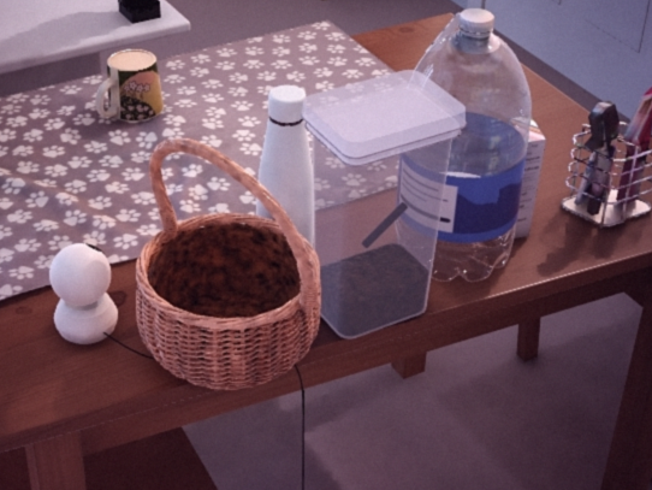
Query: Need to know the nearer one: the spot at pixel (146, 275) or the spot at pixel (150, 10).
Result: spot at pixel (146, 275)
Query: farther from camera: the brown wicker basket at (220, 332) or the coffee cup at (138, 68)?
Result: coffee cup
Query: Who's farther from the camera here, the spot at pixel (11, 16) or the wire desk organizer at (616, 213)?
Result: spot at pixel (11, 16)
